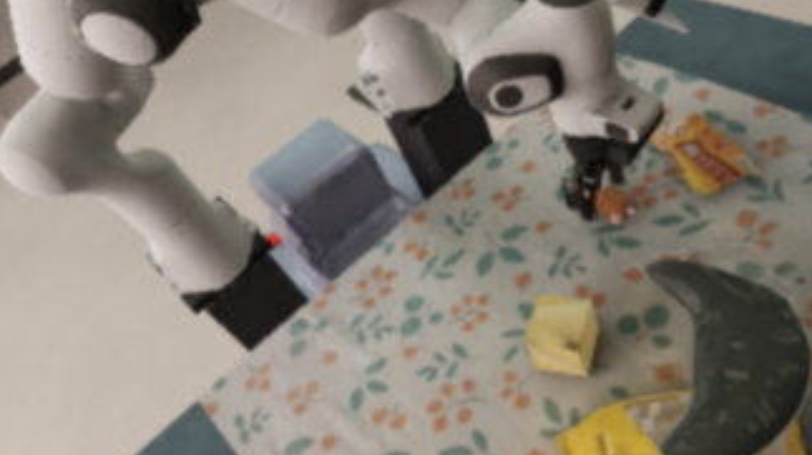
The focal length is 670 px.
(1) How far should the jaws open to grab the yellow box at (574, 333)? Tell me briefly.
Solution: roughly 8.5 cm
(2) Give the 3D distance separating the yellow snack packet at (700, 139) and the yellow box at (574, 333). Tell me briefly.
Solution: Estimated: 39.2 cm.
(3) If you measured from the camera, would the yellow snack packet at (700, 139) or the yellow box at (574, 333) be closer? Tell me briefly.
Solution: the yellow box
